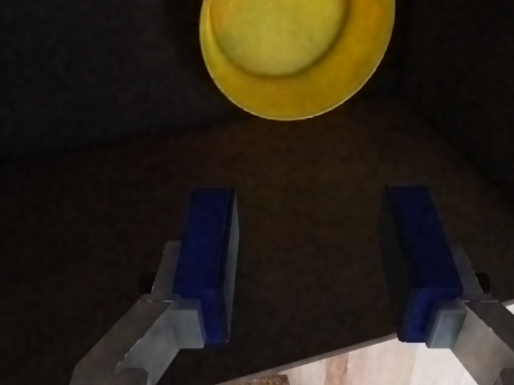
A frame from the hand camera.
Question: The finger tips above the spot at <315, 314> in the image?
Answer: Yep.

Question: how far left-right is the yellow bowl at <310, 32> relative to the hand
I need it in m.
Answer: Right by 0.012 meters.

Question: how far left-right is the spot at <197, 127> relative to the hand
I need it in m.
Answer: Left by 0.068 meters.

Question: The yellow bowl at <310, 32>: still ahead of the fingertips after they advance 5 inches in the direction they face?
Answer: Yep.

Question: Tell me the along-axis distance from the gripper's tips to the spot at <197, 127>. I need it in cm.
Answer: Approximately 18.9 centimeters.

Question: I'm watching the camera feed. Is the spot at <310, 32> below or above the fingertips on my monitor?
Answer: Above.

